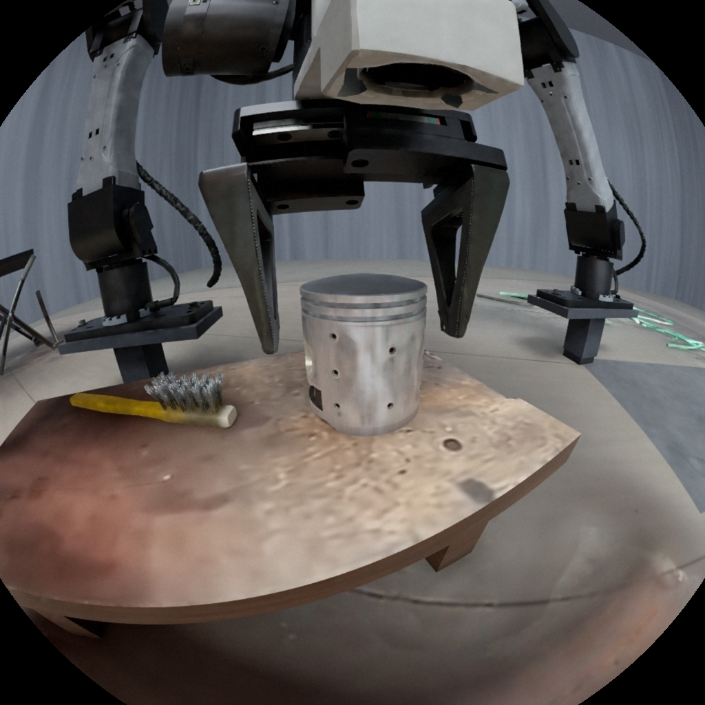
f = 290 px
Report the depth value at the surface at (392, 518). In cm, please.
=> 7.8
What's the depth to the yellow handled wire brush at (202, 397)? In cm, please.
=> 11.9
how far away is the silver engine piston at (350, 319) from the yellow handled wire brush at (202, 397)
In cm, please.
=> 7.8
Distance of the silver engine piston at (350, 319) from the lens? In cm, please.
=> 10.0
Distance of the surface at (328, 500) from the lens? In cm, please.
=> 8.6
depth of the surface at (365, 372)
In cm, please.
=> 10.6
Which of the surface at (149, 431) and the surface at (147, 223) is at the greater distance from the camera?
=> surface at (147, 223)
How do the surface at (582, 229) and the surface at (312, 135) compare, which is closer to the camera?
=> surface at (312, 135)
